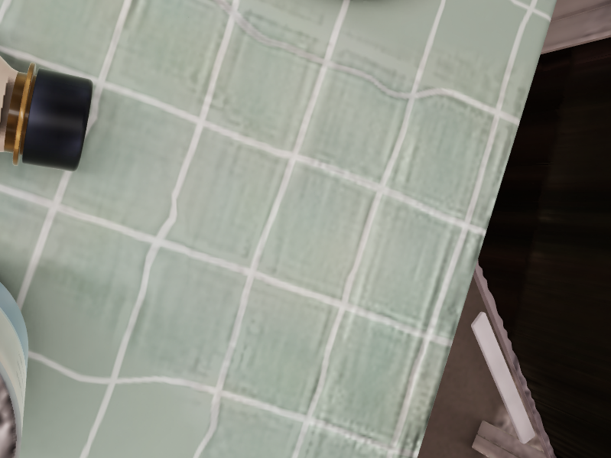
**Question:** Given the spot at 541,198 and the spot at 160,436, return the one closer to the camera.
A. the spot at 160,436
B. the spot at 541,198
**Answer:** A.

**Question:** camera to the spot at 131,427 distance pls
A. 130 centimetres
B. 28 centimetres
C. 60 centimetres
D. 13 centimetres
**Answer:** B.

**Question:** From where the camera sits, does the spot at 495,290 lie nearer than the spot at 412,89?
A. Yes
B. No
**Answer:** B.

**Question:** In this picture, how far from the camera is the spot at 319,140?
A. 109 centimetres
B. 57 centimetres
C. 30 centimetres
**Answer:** C.

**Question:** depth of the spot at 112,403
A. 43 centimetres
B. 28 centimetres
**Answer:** B.

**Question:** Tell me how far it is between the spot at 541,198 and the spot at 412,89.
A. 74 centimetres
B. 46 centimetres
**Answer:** B.

